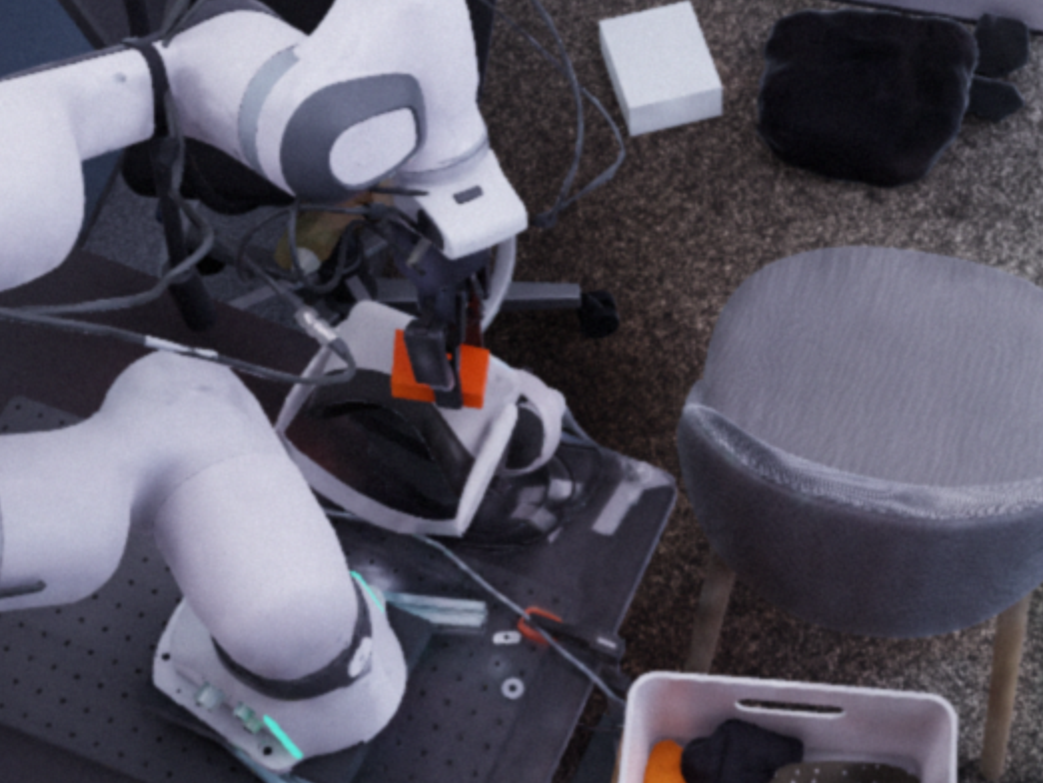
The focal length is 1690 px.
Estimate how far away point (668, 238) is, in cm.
274.8
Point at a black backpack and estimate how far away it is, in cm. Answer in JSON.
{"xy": [880, 84], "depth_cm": 270.7}
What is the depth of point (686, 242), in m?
2.743
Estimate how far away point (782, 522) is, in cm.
171.3
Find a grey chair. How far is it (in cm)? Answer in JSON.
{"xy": [984, 472], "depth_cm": 195.7}
